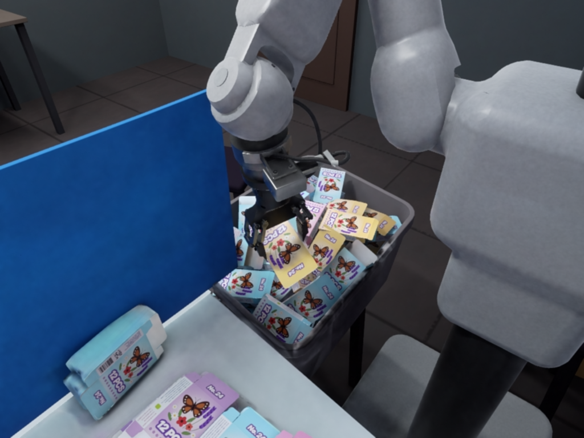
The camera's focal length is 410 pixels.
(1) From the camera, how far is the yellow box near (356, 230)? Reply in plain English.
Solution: The photo places the yellow box near (356, 230) at a depth of 89.7 centimetres.
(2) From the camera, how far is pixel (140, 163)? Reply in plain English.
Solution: The photo places pixel (140, 163) at a depth of 56.2 centimetres.
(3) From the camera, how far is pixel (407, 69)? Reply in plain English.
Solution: The photo places pixel (407, 69) at a depth of 50.9 centimetres.
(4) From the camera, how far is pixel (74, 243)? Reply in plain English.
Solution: The photo places pixel (74, 243) at a depth of 53.7 centimetres.
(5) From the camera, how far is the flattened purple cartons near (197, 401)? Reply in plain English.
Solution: The photo places the flattened purple cartons near (197, 401) at a depth of 58.5 centimetres.
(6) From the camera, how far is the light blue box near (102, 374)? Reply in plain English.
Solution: The photo places the light blue box near (102, 374) at a depth of 58.8 centimetres.
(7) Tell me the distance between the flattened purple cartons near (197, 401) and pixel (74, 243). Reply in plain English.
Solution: Measured point to point, the flattened purple cartons near (197, 401) and pixel (74, 243) are 27.6 centimetres apart.
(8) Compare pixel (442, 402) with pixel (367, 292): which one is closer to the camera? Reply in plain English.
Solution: Of pixel (442, 402) and pixel (367, 292), the camera is closer to pixel (442, 402).
